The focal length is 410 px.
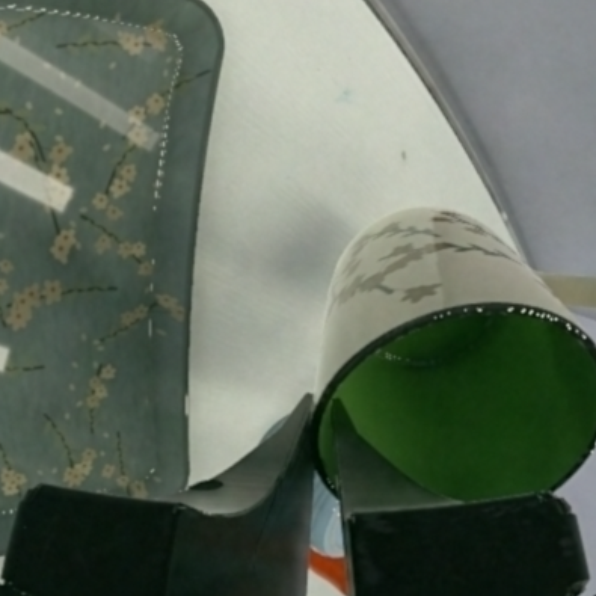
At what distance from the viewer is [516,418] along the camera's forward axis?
16.0 centimetres

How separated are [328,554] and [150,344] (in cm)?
19.4

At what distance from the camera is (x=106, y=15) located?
0.158 meters

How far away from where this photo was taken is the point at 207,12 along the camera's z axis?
175 mm

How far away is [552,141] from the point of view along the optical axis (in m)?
0.329

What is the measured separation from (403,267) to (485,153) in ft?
1.239

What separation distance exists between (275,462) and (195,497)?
0.026 meters

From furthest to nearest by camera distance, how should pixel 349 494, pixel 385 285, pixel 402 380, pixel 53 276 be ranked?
pixel 402 380
pixel 53 276
pixel 385 285
pixel 349 494

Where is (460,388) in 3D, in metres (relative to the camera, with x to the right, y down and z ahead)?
(0.087, 0.048, 0.205)

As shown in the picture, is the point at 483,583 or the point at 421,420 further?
the point at 421,420

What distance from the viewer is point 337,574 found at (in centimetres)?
32.6

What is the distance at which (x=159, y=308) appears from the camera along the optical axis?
0.225 m

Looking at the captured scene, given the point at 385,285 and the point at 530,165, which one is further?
the point at 530,165

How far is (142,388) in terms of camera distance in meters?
0.234

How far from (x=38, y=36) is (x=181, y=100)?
0.085 m

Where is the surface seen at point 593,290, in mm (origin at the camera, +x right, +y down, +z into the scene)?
(131, -5, 151)

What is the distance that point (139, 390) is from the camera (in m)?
0.232

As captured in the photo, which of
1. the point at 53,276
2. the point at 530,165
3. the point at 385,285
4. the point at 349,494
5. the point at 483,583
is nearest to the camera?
the point at 483,583

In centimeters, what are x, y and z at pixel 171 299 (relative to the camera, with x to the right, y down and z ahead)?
(-7.0, 0.0, 22.1)

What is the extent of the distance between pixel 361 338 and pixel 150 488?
214mm

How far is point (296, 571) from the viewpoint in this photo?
87mm

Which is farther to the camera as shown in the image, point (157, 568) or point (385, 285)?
point (385, 285)

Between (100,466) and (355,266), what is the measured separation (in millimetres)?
199
